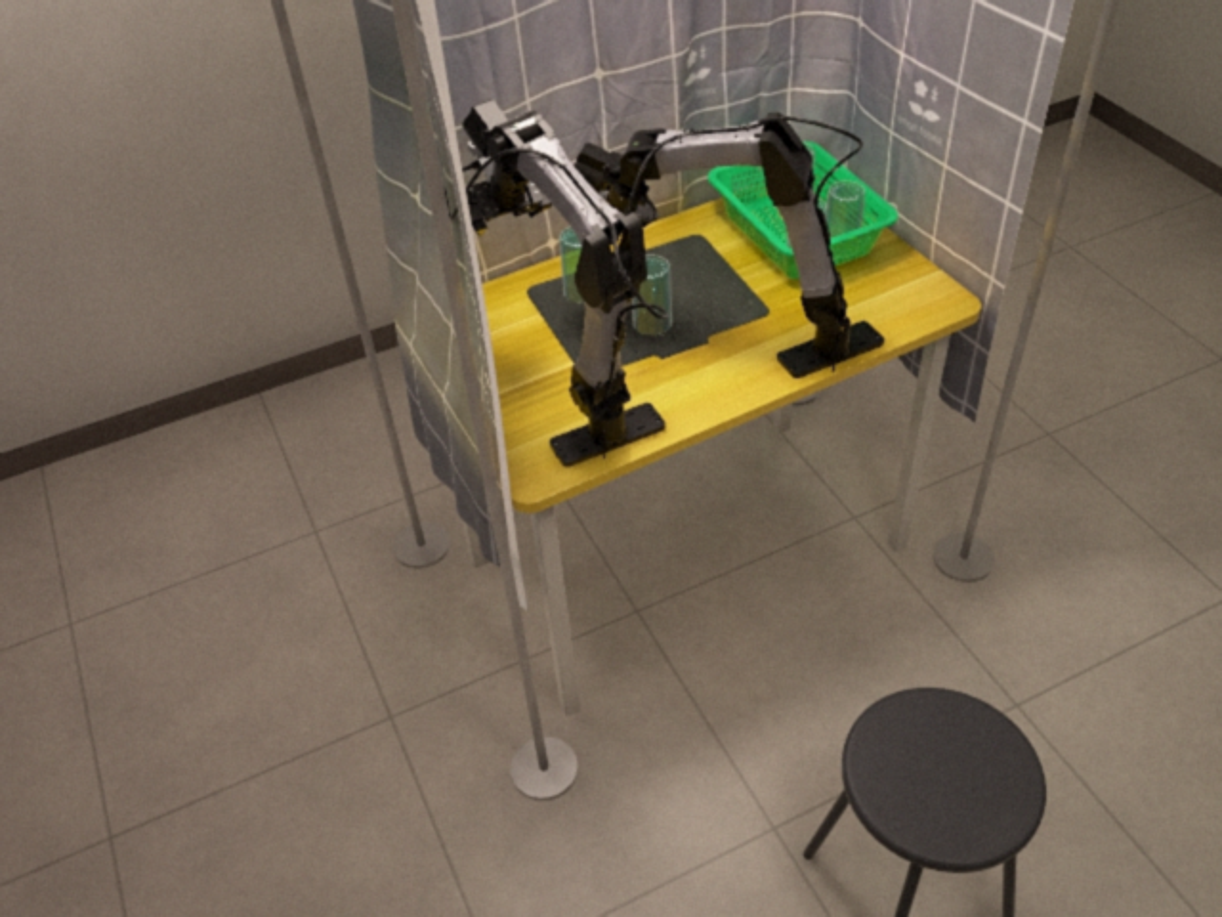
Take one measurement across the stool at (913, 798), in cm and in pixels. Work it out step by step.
Physical size ≈ 29.4 cm
Edges: (842, 772), (1028, 841)
Apparent size = √((1028 − 842)² + (841 − 772)²) = 198 px
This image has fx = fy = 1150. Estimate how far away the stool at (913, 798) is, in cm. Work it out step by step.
Distance = focal length × physical size ÷ apparent size = 1150 × 29.4 ÷ 198 = 170.8 cm
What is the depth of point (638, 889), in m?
2.202
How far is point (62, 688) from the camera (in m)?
2.592
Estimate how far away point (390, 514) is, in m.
2.907
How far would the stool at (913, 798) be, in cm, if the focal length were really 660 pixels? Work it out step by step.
Distance = focal length × physical size ÷ apparent size = 660 × 29.4 ÷ 198 = 98.0 cm
